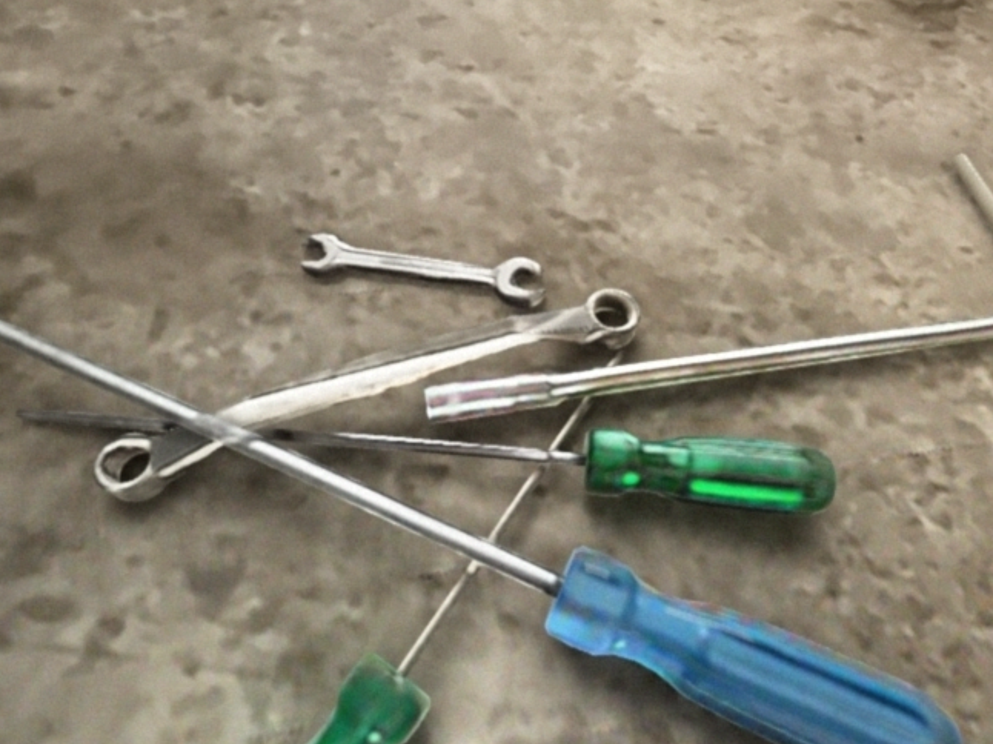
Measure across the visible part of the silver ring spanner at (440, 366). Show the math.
Actual size ≈ 17.1 cm
Edge pixels: (234, 424), (640, 310)
Apparent size = sqrt((640 - 234)^2 + (424 - 310)^2) = 422 px
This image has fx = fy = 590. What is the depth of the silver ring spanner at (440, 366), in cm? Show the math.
Distance = focal length * actual size / apparent size = 590 * 17.1 / 422 = 23.9 cm
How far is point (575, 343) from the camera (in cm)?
25.4
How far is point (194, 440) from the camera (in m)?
0.21
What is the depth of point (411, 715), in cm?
17.7
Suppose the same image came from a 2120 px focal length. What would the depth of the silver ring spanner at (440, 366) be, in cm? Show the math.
Distance = focal length * actual size / apparent size = 2120 * 17.1 / 422 = 85.9 cm
